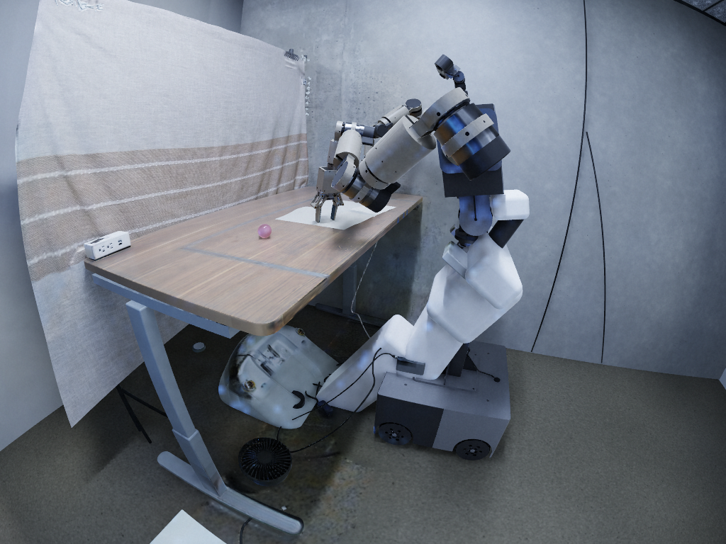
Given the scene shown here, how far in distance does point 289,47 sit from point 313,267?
183.2 centimetres

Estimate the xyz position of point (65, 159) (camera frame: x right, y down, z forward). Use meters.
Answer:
(-0.841, -0.320, 0.584)

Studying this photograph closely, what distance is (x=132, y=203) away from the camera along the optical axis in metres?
0.85

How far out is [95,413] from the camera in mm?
1104

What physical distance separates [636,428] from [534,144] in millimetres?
1638

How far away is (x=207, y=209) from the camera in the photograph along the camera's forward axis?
121.3 cm

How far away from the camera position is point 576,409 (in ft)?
4.34

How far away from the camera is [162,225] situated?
994 mm

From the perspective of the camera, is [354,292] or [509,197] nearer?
[509,197]

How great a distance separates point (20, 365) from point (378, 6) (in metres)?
2.74

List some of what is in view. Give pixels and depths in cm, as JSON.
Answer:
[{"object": "white power strip", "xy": [109, 244], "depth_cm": 72.6}, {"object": "floor fan", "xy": [277, 459], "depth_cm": 102.9}]

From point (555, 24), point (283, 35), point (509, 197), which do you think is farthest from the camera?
point (283, 35)

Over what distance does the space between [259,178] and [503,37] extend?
1.53 metres

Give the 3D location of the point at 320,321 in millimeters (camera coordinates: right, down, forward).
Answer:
(-289, 337, 2127)

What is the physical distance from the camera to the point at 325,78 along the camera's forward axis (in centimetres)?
172.7

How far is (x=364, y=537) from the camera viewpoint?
817mm

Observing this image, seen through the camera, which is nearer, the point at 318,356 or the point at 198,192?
the point at 198,192

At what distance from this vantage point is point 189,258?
0.73 m
